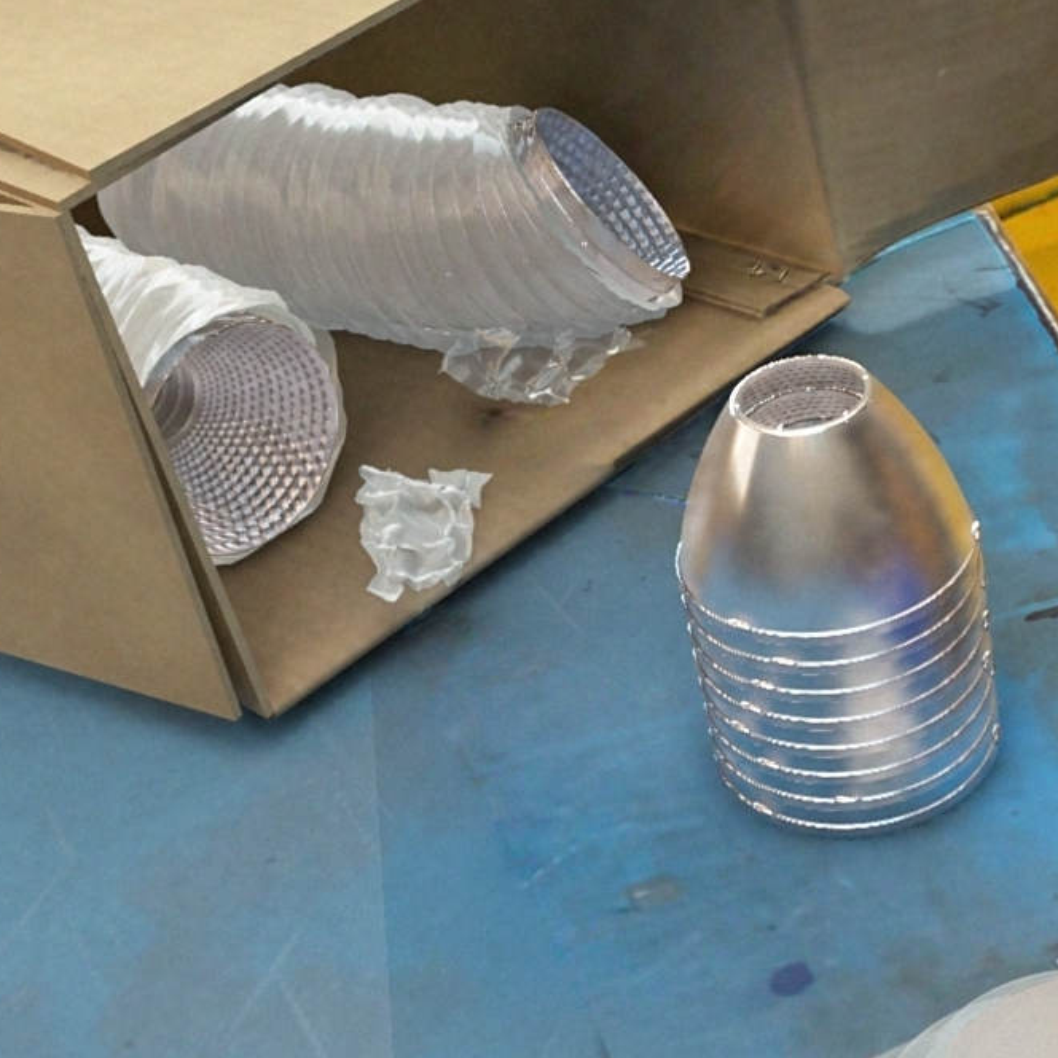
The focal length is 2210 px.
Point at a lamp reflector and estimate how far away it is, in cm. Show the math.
Pixel: (765, 520)
Opposite edges: (678, 585), (932, 440)
Size in the image = √((932 − 678)² + (585 − 440)²) = 292 px
Actual size ≈ 6.7 cm
Distance = focal length × actual size ÷ size in the image = 2210 × 6.7 ÷ 292 = 50.7 cm
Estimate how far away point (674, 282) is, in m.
0.695
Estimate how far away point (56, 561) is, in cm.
60.2
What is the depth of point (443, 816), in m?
0.571
